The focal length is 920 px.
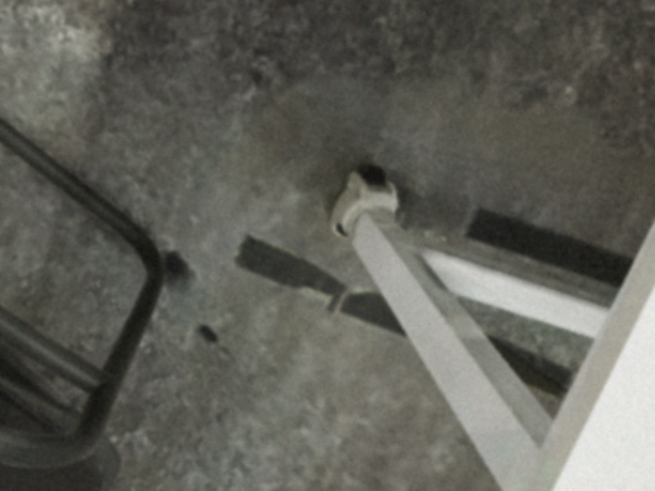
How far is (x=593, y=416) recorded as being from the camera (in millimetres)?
609

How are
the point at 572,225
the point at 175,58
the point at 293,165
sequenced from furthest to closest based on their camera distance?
the point at 572,225, the point at 293,165, the point at 175,58

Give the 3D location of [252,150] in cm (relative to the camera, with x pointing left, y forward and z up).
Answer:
(10.7, 131.6, 13.5)

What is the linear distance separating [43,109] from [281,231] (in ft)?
1.23

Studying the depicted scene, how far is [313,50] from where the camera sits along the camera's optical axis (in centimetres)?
128.7

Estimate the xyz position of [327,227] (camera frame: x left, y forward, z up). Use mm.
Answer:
(0, 1376, 27)

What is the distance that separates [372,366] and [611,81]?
0.57m

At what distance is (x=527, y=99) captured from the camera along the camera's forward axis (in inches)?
53.94

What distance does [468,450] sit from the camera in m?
1.55

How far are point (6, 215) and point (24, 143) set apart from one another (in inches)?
4.57

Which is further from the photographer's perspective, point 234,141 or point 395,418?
point 395,418

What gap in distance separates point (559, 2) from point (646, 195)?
0.34 metres

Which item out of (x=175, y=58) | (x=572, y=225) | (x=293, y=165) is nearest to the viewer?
(x=175, y=58)

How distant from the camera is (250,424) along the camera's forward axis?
1459 mm

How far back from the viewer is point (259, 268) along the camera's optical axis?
4.514 feet

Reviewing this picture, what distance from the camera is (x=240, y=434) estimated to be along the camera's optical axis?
1461 millimetres

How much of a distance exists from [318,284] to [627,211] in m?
0.50

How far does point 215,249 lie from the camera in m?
1.35

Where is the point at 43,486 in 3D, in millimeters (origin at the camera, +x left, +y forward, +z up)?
(285, 924, -242)

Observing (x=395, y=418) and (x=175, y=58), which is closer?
(x=175, y=58)

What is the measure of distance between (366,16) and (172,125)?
310mm

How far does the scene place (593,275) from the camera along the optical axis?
1488mm

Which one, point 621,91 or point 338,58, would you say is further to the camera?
point 621,91
